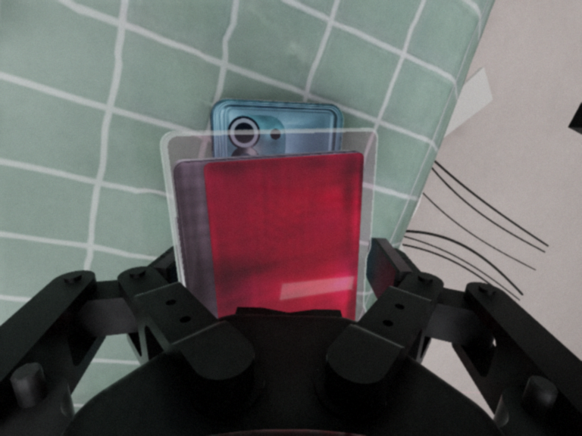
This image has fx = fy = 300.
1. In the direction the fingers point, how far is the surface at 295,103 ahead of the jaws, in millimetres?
33 mm.
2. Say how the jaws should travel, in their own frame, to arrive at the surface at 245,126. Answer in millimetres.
Left 22 mm / up 60 mm / forward 24 mm.
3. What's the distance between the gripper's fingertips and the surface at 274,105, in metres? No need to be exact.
0.08 m.
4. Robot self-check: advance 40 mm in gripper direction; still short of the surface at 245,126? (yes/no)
No.
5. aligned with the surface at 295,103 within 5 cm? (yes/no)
No.
